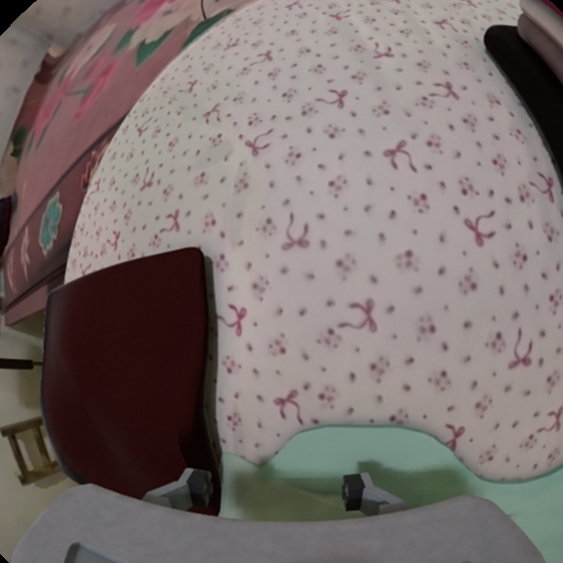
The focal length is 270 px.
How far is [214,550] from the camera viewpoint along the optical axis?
0.194ft

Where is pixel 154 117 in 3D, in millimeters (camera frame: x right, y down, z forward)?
(-171, -219, 286)

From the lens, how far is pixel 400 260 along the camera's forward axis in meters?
0.176

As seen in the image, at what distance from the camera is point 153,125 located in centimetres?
28.5

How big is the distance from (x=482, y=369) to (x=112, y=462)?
350 mm

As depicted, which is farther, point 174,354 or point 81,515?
point 174,354

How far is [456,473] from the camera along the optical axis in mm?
137

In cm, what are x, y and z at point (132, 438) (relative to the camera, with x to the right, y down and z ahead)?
(-13.4, 13.6, 18.4)

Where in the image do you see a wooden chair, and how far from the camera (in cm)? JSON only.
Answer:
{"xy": [52, 469], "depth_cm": 76.6}

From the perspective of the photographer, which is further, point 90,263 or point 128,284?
point 90,263

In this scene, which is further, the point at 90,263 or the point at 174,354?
the point at 90,263

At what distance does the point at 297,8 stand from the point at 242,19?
84 millimetres

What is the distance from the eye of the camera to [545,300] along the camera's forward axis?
13.1cm

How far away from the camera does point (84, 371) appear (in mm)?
202

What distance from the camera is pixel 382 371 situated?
0.174m

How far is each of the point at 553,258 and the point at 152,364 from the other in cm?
33.4

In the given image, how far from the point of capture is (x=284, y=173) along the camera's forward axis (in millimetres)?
212

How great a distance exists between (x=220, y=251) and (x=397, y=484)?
0.243 m
